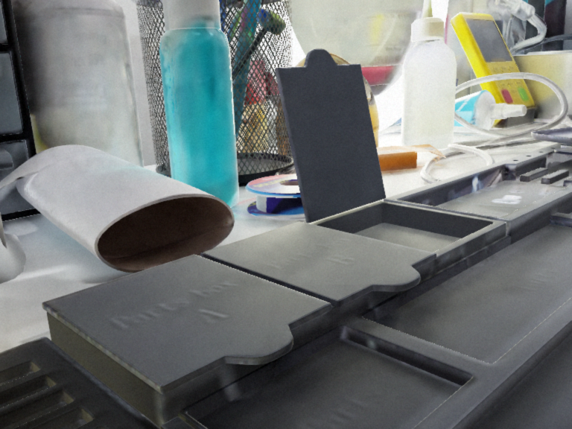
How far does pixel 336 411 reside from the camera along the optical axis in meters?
0.096

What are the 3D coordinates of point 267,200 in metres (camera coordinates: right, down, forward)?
(-0.008, -0.006, 0.228)

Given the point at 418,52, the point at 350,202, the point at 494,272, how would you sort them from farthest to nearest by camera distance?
the point at 418,52
the point at 350,202
the point at 494,272

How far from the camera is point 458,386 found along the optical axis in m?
0.102

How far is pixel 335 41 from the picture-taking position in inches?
18.12

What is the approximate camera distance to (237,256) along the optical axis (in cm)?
14.9

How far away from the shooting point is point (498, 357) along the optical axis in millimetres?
111

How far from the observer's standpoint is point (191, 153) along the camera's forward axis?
23.0 centimetres

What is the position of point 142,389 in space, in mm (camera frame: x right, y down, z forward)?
(-25, 31, 95)

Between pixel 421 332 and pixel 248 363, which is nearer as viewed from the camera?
pixel 248 363

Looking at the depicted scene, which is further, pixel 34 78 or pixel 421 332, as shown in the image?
pixel 34 78

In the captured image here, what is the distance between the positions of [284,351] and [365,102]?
12.6cm

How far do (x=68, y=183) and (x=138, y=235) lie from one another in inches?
1.22

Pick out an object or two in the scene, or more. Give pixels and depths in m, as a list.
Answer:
- translucent white squeeze bottle (418, 91): 0.362 m
- blue spray bottle (209, 125): 0.228 m
- black mesh pen cup (246, 164): 0.342 m
- white hollow roll (102, 202): 0.174 m
- dark grey box lid (137, 325): 0.111 m

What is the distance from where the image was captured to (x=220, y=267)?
0.464ft

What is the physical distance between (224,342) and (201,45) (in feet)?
0.494

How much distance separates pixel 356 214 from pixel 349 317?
7.7 cm

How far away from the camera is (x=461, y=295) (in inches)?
5.54
